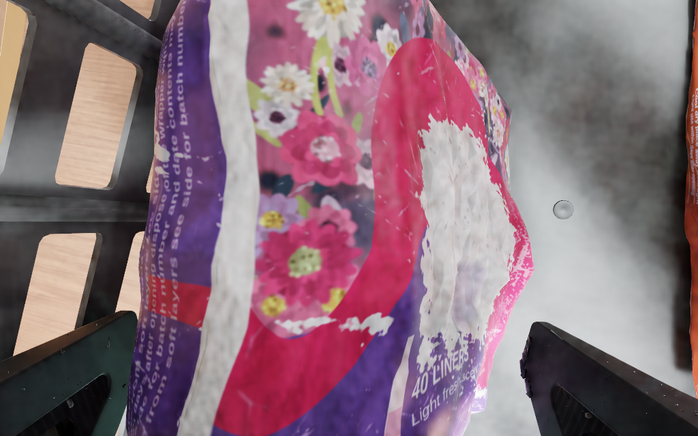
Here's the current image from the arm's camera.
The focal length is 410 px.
- I need the approach-axis distance from the fingertips to pixel (641,192). Roughly is fine.
- Roughly 0.08 m.
- what's the forward distance to pixel (630,75) from the fingertips along the gripper's axis
Roughly is fine.
- Roughly 0.11 m.
- Does aligning the hand with pixel (641,192) involve moving right? Answer yes or no.
- Yes.
- To center pixel (119,3) on the gripper's axis, what sideways and vertical motion is required? Roughly is fine.
- Left by 0.04 m, then up by 0.07 m.
- Which way should I jog the tool to line it up with pixel (630,75), left or right?
- Right.
- need the TCP aimed at pixel (630,75), camera frame up or down?
- Up.
